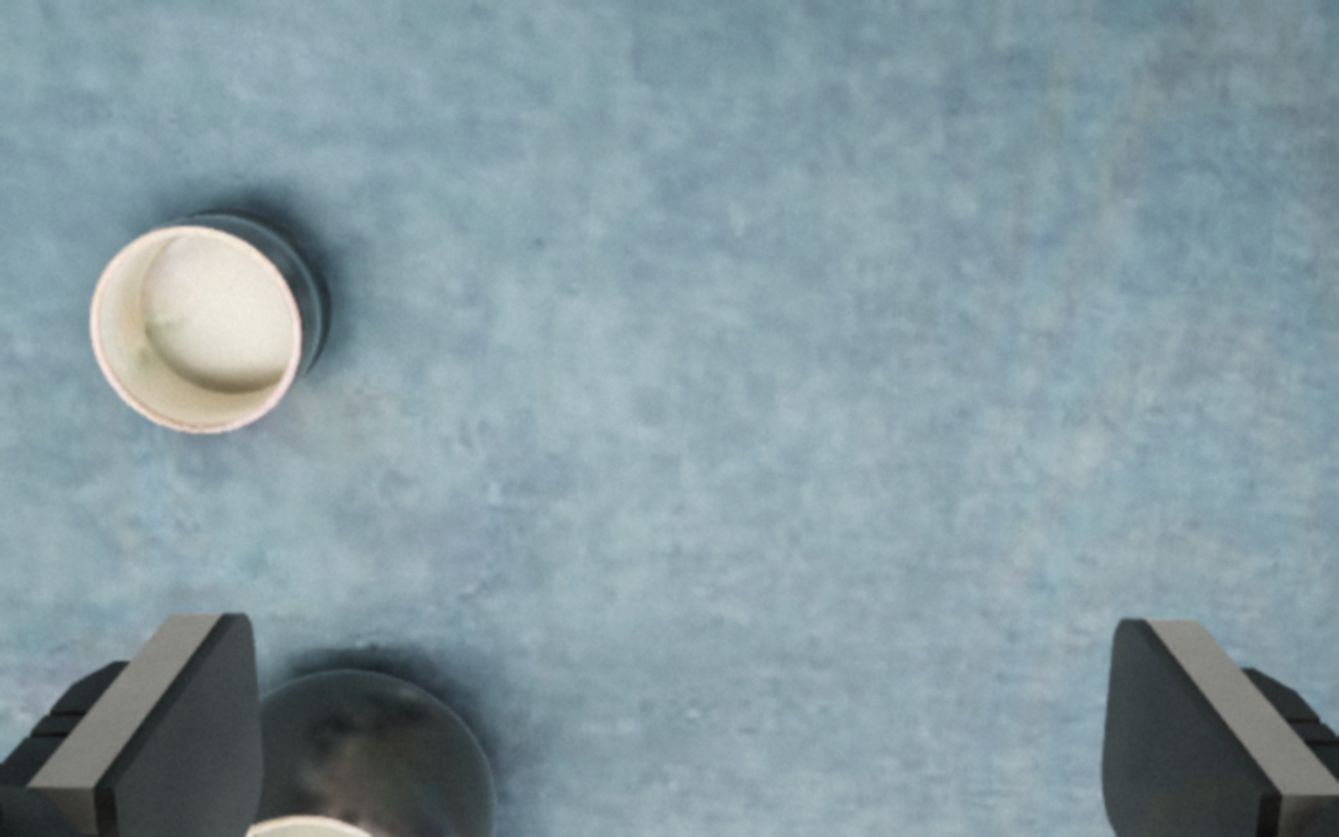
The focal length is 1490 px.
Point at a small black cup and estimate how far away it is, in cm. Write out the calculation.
Pixel: (250, 289)
Edge pixels: (104, 373), (320, 266)
Span in the image = sqrt((320 - 104)^2 + (373 - 266)^2) = 241 px
Physical span: about 6.5 cm
Distance = focal length * physical span / span in the image = 1490 * 6.5 / 241 = 40.2 cm
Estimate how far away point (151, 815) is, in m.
0.119
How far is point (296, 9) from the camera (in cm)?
41.2
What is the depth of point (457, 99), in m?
0.419
